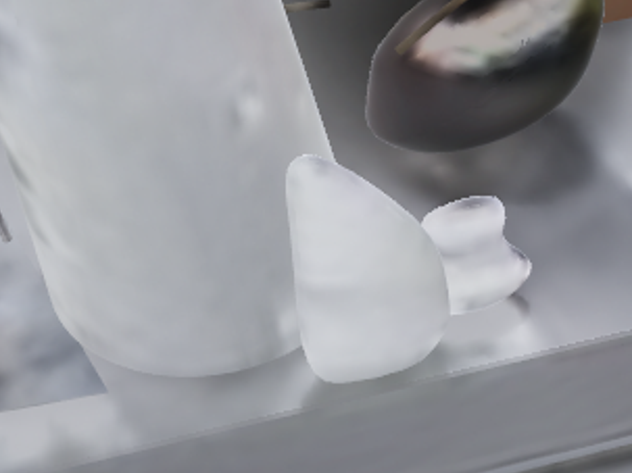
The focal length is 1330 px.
Ranking the surface at (462, 15) and the surface at (169, 207) by depth, the farther comes out as the surface at (462, 15).
The actual distance between the surface at (462, 15) and the surface at (169, 207) is close to 133 mm.
The distance between the lens and the white rounded teardrop near (368, 238) is 350 mm.
From the lens, the surface at (147, 269) is about 368 mm away.
Looking through the camera, the surface at (195, 82) is about 336 mm away.
Relative to the camera, the surface at (159, 117) sits at a depth of 338 mm.
